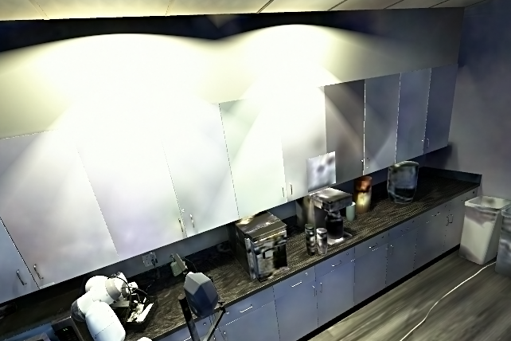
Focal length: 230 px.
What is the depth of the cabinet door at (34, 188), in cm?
135.1
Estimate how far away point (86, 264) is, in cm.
149.2
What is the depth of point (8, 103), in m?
1.173
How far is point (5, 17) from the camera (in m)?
1.080
